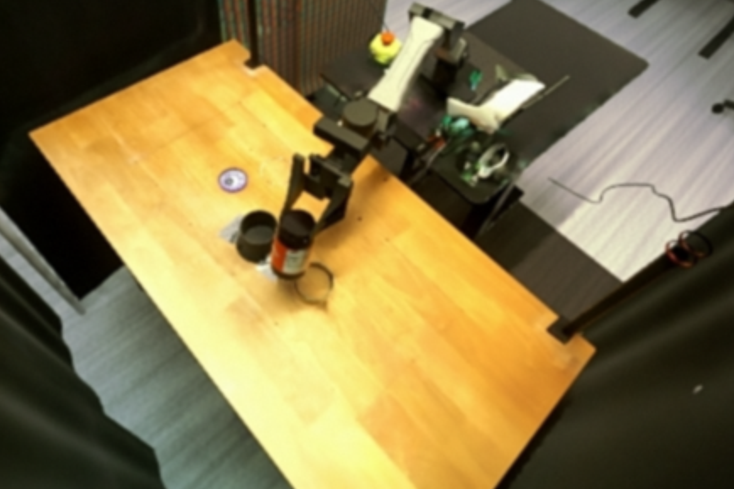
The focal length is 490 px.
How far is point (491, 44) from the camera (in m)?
1.547
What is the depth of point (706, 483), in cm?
46.2
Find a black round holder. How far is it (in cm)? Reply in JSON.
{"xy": [254, 249], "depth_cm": 98.3}
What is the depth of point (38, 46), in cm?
110.9
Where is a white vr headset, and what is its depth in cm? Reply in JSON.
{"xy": [486, 109], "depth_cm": 107.4}
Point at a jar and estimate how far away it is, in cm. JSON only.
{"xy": [300, 224], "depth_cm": 83.1}
